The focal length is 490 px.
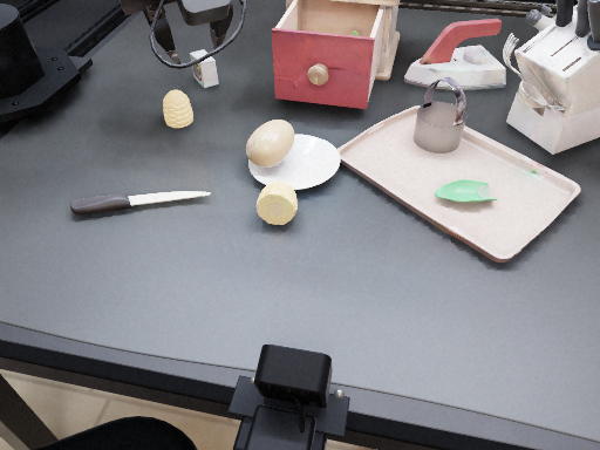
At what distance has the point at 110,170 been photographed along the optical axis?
52.9cm

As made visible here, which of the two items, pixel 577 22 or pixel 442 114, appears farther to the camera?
pixel 442 114

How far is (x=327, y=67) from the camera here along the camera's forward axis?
56.7cm

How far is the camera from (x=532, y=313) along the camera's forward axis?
0.394 m

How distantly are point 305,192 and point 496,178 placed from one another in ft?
0.663

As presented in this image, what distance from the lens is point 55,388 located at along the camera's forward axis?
115.9 centimetres

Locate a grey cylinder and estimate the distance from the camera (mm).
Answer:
[444, 136], 526 mm

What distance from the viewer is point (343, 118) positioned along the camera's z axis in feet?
1.969

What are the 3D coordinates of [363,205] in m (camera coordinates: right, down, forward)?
(0.064, -0.019, 0.487)

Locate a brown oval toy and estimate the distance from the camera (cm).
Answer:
(270,154), 49.5 cm

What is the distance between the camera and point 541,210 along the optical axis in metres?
0.477

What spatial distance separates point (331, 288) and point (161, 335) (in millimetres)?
142

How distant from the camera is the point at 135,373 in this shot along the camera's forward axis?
36.0 centimetres

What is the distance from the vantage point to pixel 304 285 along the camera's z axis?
16.28 inches

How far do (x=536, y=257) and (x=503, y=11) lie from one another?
1.862 ft

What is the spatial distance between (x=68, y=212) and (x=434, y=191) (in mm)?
368

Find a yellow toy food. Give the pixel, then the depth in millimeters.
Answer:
(274, 196), 443 millimeters

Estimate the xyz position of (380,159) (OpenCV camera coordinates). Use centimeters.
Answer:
(8.9, -7.2, 53.6)

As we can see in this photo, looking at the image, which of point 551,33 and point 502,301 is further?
point 551,33

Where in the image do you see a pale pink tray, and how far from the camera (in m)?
[372,151], 0.547 m

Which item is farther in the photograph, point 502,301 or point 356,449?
point 356,449
